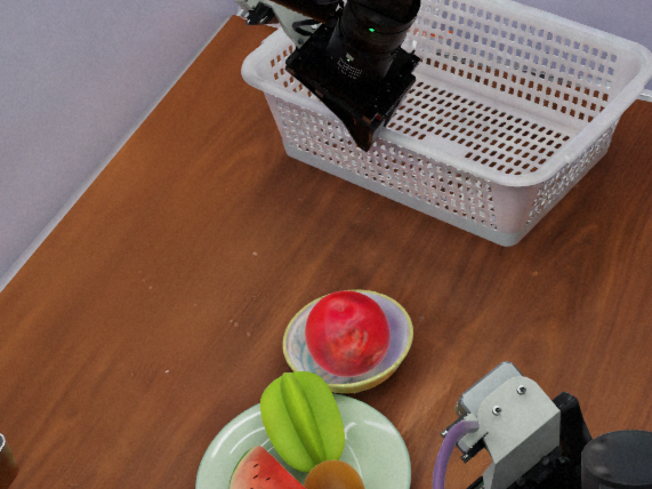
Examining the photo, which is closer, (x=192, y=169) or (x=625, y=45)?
(x=625, y=45)

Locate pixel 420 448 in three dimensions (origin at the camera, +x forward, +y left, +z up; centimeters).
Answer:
(126.1, -8.3, -17.9)

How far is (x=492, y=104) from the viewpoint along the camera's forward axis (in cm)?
152.0

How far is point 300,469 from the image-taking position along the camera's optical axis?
1.216 metres

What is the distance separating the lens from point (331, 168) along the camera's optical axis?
1440 millimetres

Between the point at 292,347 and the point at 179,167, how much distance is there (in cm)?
32.9

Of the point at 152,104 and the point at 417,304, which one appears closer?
the point at 417,304

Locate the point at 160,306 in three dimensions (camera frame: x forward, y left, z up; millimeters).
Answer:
(1422, 164, -62)

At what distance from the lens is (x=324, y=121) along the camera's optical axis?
4.532ft

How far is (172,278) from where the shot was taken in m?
1.447

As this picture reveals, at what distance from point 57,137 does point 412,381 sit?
0.475m

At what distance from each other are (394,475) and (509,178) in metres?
0.276

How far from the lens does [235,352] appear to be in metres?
1.367

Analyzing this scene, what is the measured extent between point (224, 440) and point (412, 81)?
0.359 meters

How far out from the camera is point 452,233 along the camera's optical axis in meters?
1.443

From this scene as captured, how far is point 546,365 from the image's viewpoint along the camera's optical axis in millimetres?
1309

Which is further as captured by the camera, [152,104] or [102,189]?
[152,104]
